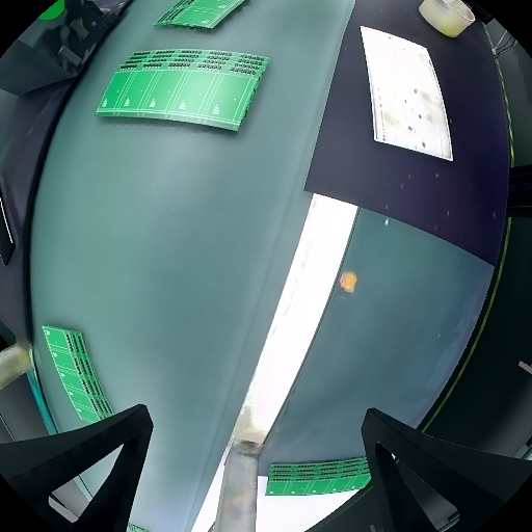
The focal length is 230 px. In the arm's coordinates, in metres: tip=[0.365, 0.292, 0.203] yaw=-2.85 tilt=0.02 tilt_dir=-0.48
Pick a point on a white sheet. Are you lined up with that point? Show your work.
White sheet: at (398, 59)
Spot straight below the gripper: (263, 302)
Error right in the image ≈ 0.168 m
Error up in the image ≈ 0.303 m
Image right, in the arm's axes = (cos(yaw), sin(yaw)) = (cos(-2.85), sin(-2.85)) = (-0.958, -0.287)
Image up, in the arm's axes = (-sin(yaw), cos(yaw)) = (0.287, -0.958)
Move = error right * image right + error up * image up = 0.168 * (-0.958, -0.287) + 0.303 * (0.287, -0.958) = (-0.074, -0.338) m
New position = tip + move = (0.365, 0.292) + (-0.074, -0.338) = (0.291, -0.046) m
Length of the move = sqrt((-0.074)^2 + (-0.338)^2) = 0.346 m
Lined up (within 0.02 m)? 0.346 >= 0.02, so no
